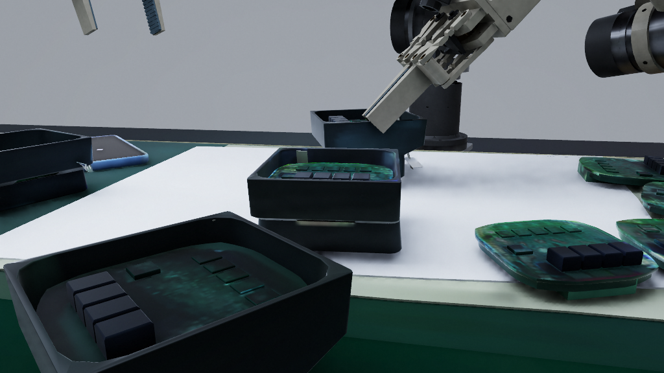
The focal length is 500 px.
How much distance separates the camera from the phone at (128, 153)? A rough figure will do. Write numbers in words.

fifty-seven centimetres

For this image, is the camera closer to the green board at (519, 246) or not, when compared with the surface at (447, 205)? Return a boolean.

true

Depth estimate for the black housing at (372, 226), please. A rough figure will do. Write numbers in words.

thirty centimetres

